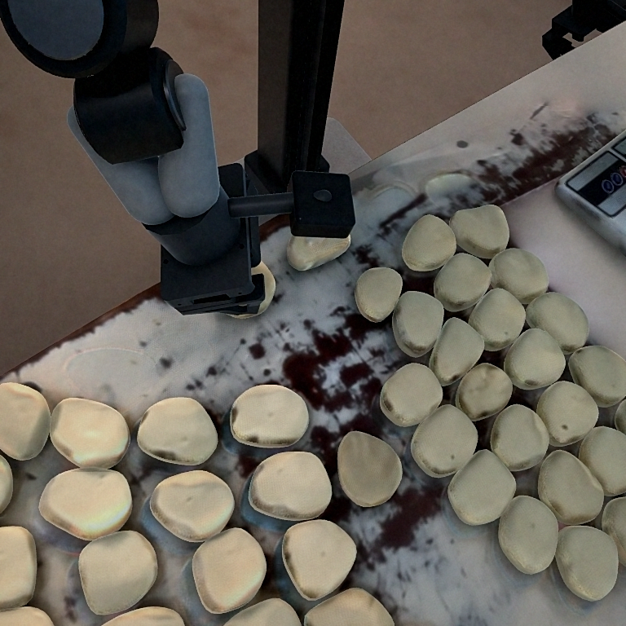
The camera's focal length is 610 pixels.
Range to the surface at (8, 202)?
Maybe 159.7 cm.
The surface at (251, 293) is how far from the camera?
About 44.2 cm from the camera.
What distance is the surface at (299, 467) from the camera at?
It's about 45.3 cm away.
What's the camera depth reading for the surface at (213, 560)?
Estimated at 41.8 cm.
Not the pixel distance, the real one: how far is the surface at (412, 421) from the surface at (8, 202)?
Best guess: 147.1 cm.
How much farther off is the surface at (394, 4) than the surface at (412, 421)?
Estimated 155.4 cm.
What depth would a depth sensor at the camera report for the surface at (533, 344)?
Close to 50.7 cm.
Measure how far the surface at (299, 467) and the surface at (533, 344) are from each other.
Somewhere around 22.0 cm.
